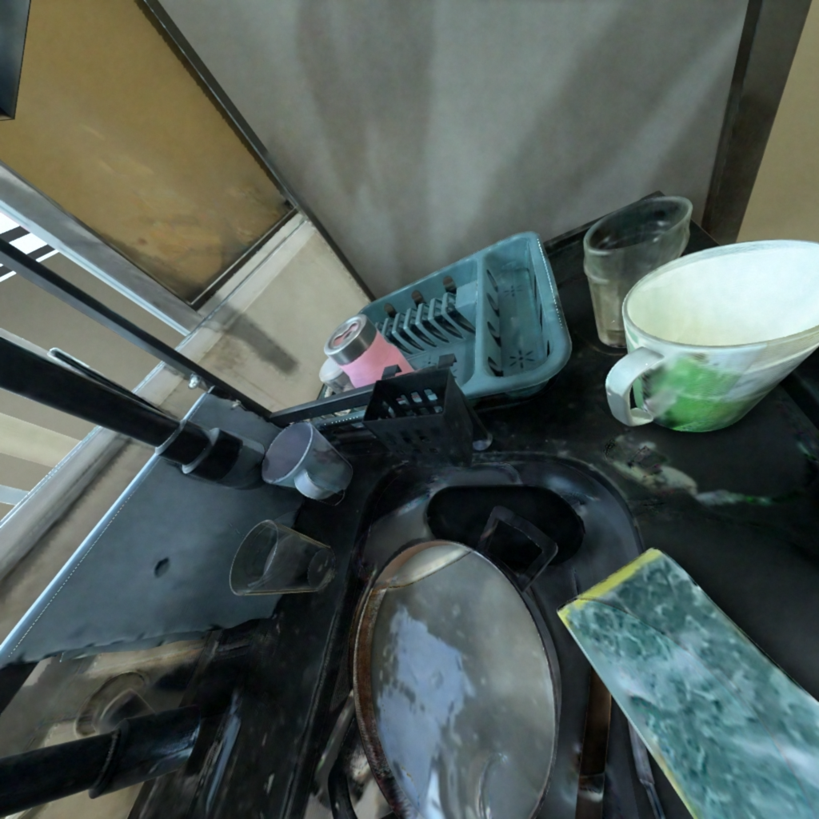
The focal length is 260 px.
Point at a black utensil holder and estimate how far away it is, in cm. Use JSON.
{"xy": [437, 445], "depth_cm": 22.2}
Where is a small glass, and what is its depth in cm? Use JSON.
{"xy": [313, 565], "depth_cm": 28.5}
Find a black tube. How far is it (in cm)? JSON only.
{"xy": [104, 749], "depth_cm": 17.2}
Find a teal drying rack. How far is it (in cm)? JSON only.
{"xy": [532, 372], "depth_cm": 25.5}
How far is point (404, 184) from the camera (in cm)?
46.9
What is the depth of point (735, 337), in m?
0.196
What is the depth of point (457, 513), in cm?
40.9
